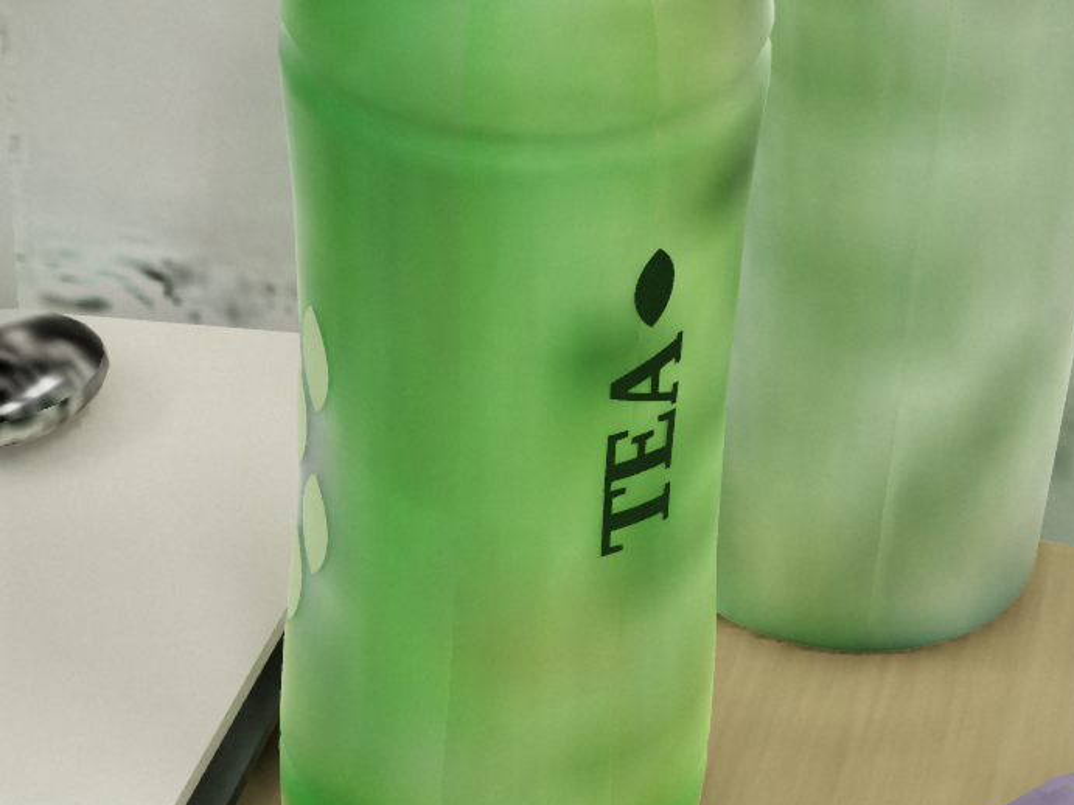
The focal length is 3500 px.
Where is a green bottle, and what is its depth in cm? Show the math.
Location: (560, 355)
Endpoints: (298, 480), (720, 480)
Size in the image = 720 - 298 = 422 px
Physical size ≈ 6.0 cm
Distance = focal length * physical size / size in the image = 3500 * 6.0 / 422 = 49.8 cm
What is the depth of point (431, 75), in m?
0.439
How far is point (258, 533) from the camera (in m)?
0.600
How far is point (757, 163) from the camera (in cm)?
55.1
